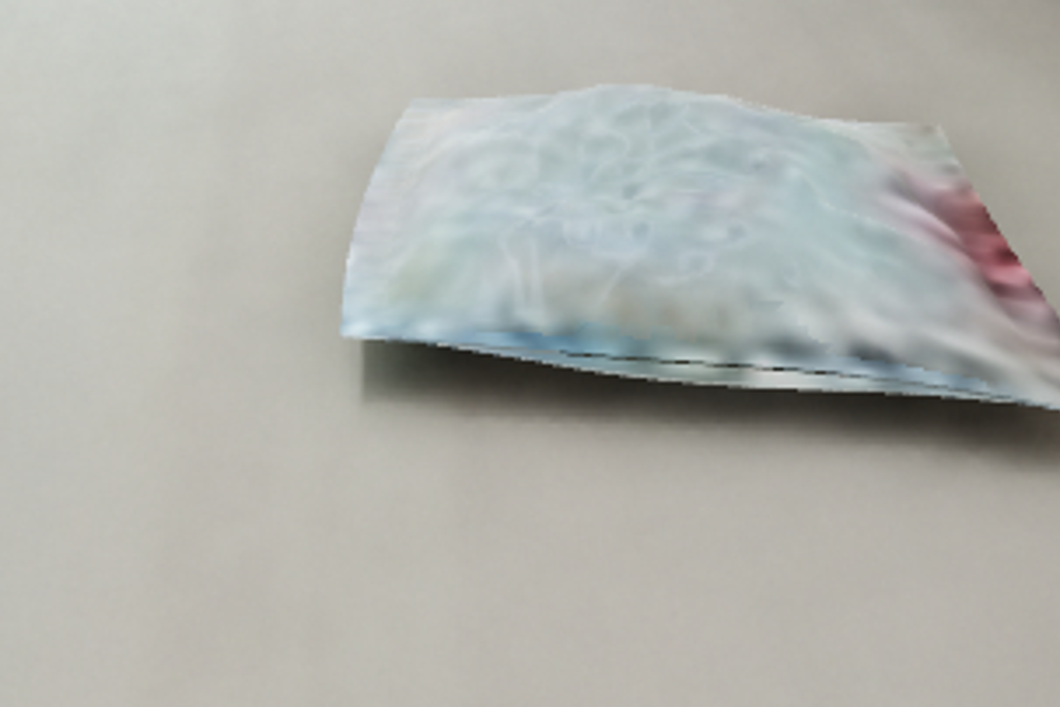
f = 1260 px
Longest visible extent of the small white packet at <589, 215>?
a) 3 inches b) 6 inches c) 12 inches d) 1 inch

a

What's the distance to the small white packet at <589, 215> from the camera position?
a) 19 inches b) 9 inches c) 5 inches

c

